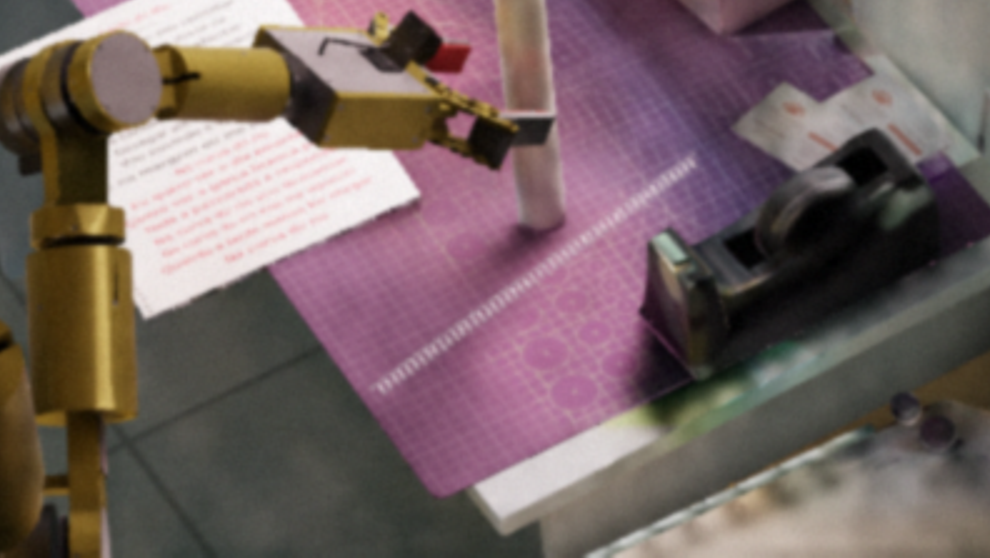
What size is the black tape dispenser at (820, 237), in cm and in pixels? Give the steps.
Real size ≈ 21.3 cm
Edges: (645, 323), (928, 185)
Apparent size = √((928 - 645)² + (323 - 185)²) = 315 px
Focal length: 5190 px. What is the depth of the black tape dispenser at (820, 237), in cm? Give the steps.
Distance = focal length · real size / apparent size = 5190 · 21.3 / 315 = 350.9 cm
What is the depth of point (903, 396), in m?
3.479
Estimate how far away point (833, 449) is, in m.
3.461
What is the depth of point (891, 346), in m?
3.579
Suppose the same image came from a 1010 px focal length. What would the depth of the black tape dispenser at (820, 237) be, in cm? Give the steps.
Distance = focal length · real size / apparent size = 1010 · 21.3 / 315 = 68.3 cm
